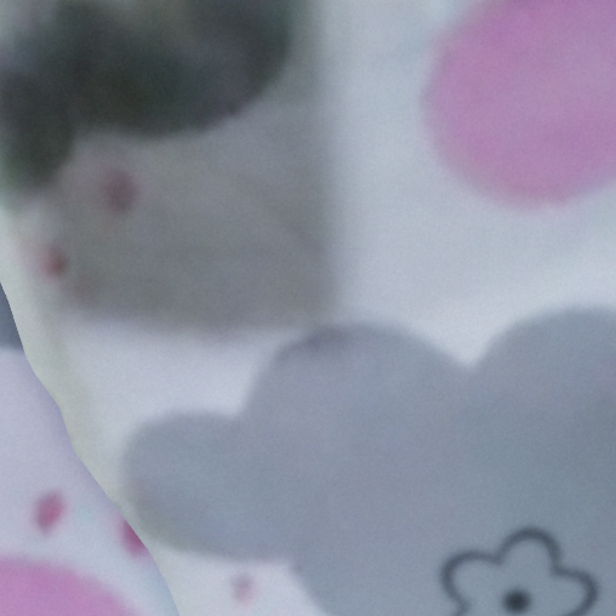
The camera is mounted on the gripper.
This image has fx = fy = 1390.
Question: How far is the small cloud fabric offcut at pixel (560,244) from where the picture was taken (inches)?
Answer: 4.8 in

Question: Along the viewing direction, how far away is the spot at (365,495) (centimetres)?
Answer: 13.0 cm

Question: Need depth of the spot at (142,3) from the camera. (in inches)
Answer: 4.7 in

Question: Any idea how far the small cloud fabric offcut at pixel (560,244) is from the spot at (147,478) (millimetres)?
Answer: 44 mm

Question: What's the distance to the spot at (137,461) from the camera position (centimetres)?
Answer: 13.1 cm

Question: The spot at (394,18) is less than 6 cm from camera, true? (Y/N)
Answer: N

